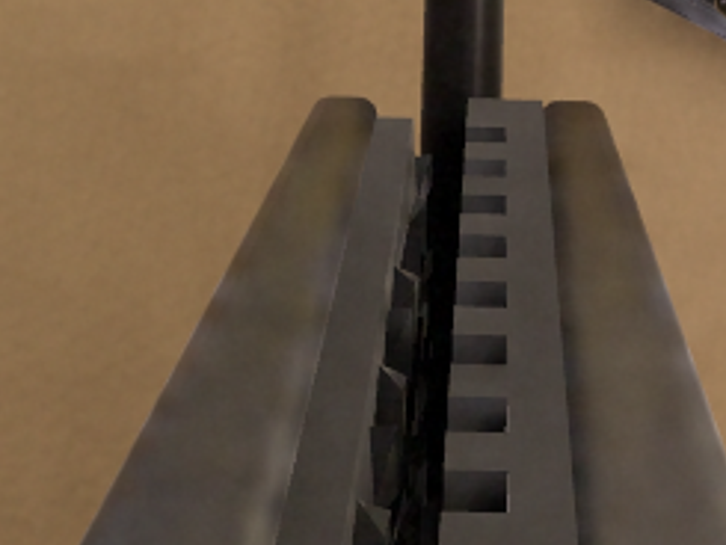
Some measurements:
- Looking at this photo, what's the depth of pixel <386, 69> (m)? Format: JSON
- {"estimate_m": 0.178}
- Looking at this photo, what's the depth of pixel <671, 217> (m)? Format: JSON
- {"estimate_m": 0.179}
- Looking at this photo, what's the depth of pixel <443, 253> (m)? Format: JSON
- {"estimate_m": 0.074}
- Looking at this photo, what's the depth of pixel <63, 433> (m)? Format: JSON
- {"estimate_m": 0.176}
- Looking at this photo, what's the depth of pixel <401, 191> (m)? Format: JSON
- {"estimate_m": 0.060}
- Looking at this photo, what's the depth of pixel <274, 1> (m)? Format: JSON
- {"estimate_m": 0.177}
